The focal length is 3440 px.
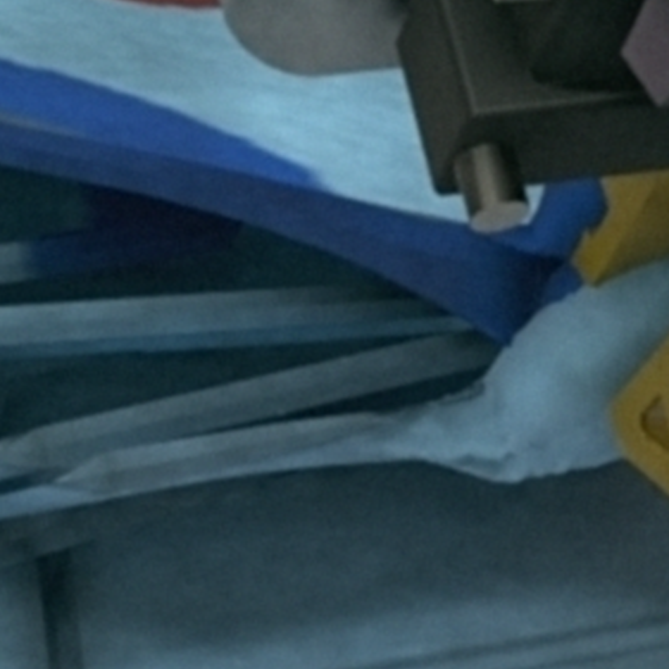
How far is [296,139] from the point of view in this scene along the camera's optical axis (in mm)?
405

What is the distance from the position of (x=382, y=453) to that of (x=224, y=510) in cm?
5.7

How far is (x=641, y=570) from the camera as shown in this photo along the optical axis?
0.384m

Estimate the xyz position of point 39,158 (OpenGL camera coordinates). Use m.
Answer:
(-0.029, 0.018, -0.345)

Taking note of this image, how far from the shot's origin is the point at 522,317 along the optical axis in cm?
33.8

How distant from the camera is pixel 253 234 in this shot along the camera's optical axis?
0.410 metres

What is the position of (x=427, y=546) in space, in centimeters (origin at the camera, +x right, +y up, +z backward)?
(1.1, -2.4, -39.1)

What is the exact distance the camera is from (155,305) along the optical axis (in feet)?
1.202

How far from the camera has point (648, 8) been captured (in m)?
0.215

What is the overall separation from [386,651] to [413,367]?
3.8 centimetres

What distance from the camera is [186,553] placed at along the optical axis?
394mm

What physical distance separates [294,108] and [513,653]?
0.249 feet

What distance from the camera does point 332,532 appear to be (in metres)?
0.394

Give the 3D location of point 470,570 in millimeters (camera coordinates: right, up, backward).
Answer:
(15, -27, -387)

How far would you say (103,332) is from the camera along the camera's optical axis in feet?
1.202
